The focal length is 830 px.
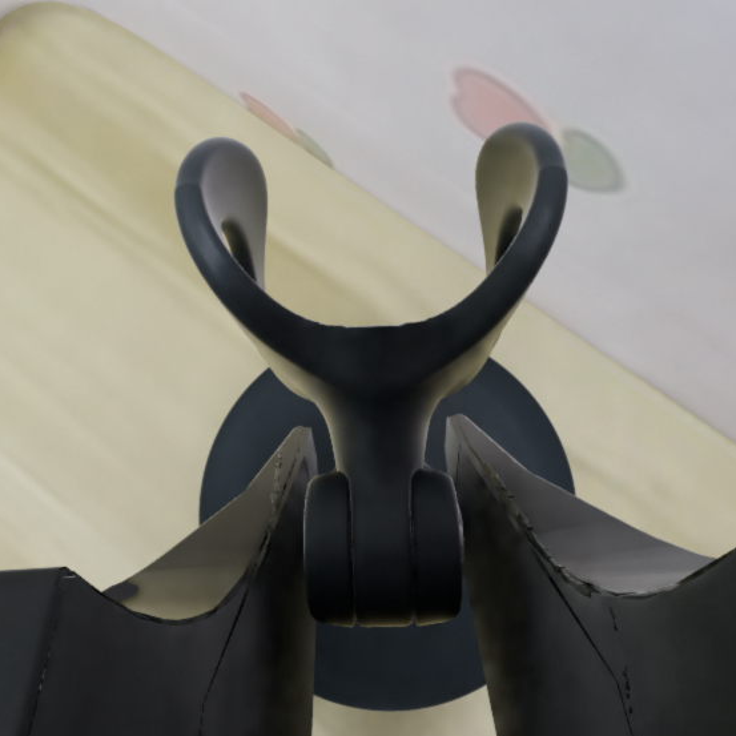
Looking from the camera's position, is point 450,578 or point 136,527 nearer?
point 450,578

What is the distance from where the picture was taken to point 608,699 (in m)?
0.07

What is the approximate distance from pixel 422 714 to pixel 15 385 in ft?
0.67

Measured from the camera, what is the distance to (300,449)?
0.443ft

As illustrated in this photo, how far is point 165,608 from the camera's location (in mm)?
72

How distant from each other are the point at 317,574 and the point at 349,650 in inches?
6.54

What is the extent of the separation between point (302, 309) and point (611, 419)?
0.13 metres

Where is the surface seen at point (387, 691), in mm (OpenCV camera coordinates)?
(6, 92, 238)

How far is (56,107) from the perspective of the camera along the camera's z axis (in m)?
0.36

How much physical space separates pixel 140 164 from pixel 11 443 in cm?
13.0

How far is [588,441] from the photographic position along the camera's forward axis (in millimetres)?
325

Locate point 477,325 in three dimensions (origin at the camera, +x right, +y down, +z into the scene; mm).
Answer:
(11, -4, 82)

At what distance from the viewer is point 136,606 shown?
0.07 m

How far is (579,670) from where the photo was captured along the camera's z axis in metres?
0.07

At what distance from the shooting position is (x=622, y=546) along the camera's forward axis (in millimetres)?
85

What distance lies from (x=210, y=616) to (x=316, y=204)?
0.29 meters

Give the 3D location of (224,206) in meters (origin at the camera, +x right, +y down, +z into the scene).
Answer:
(-0.017, -0.019, 0.095)

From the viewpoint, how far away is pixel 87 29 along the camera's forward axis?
37.0cm

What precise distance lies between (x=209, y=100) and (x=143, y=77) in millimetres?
33

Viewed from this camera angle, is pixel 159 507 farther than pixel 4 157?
No

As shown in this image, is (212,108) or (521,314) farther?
(212,108)

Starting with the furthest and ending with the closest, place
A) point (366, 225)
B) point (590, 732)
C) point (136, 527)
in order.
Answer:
point (366, 225) > point (136, 527) > point (590, 732)

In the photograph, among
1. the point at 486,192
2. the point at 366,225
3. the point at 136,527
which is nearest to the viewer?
the point at 486,192
